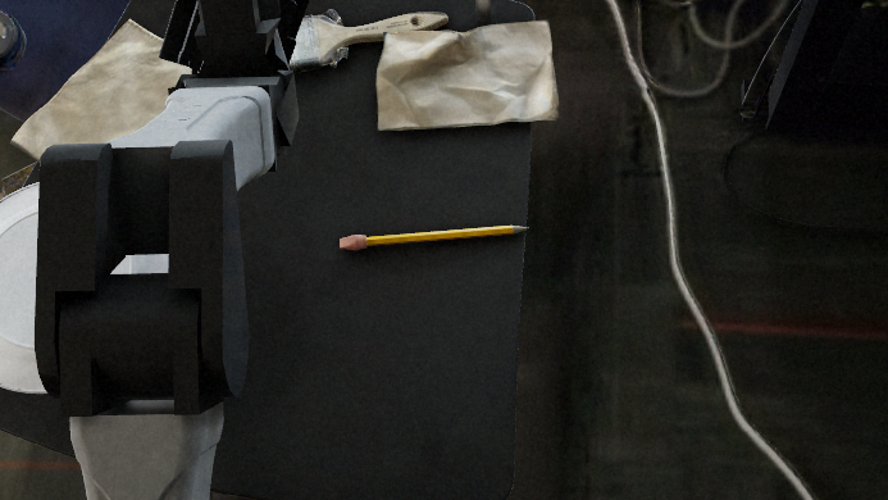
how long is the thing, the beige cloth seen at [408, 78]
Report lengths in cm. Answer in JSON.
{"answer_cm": 16.5}
